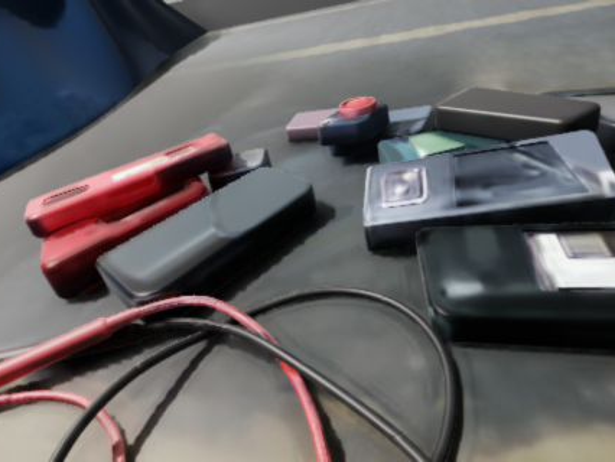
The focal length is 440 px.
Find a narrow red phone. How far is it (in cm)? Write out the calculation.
Location: (165, 166)
Endpoints: (26, 223), (227, 143)
Apparent span = sqrt((227 - 26)^2 + (223 - 143)^2) = 216 px
True span ≈ 11.8 cm
Distance = focal length * true span / apparent span = 440 * 11.8 / 216 = 24.0 cm
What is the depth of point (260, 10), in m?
1.323
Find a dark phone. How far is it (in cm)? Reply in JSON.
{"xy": [523, 121], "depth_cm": 22.2}
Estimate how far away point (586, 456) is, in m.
0.112
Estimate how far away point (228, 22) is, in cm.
136.1
